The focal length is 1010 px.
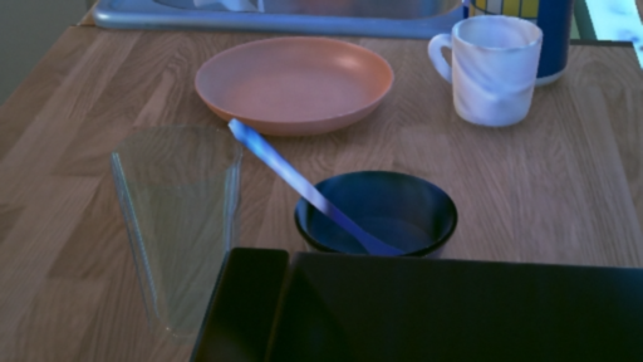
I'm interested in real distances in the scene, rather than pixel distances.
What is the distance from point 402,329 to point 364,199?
0.477 m

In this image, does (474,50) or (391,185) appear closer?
(391,185)

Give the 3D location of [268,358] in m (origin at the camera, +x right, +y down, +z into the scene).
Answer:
(-0.017, 0.057, 0.328)

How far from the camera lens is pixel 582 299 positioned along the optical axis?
0.341m

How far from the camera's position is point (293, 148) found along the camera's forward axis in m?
0.928

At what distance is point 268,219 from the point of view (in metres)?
0.827

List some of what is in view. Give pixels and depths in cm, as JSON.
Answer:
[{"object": "white mug", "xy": [502, 45], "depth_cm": 98.4}, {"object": "pinkish orange plate", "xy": [295, 81], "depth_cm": 104.1}, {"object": "blue utensil", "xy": [299, 184], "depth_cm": 77.1}, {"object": "clear drinking glass", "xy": [189, 236], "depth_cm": 63.8}]

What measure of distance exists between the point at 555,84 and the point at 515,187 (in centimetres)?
21.4

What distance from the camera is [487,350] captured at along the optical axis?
320 millimetres

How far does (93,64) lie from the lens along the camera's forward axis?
109.6 centimetres

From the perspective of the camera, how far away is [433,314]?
0.336 metres

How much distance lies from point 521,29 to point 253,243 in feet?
1.160

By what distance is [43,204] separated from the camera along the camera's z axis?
853mm

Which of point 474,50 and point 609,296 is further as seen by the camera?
point 474,50

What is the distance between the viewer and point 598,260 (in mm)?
770

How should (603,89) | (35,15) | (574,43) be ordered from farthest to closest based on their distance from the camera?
(35,15) > (574,43) > (603,89)

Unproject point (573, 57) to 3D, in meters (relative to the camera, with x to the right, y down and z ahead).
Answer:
(0.271, -0.133, 1.093)
